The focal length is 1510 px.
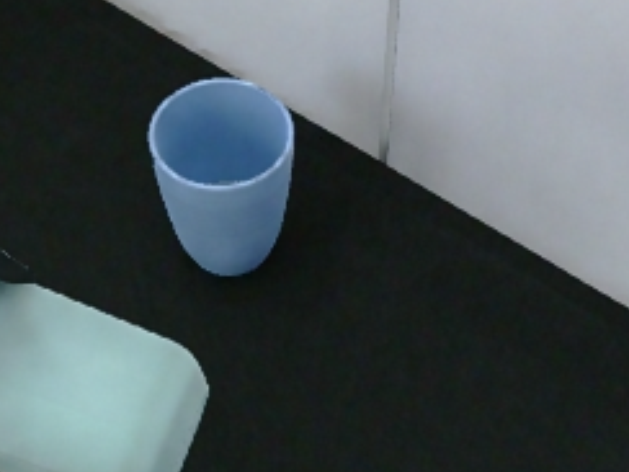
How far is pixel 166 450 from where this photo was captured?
20.74 inches

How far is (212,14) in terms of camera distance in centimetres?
97.4

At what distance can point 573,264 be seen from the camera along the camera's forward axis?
0.905m

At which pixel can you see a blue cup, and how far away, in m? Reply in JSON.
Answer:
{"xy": [220, 210], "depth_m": 0.822}

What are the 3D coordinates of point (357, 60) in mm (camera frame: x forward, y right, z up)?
(898, 25, 103)

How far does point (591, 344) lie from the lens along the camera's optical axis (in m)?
0.875

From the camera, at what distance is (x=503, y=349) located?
34.38 inches

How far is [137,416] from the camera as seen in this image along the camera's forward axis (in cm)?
52.2

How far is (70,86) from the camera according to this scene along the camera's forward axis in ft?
3.229

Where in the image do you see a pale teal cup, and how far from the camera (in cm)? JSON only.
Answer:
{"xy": [119, 421], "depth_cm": 52.1}

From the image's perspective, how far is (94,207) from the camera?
93.0 cm

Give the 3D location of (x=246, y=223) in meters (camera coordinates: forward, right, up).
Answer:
(0.838, -0.038, 0.007)
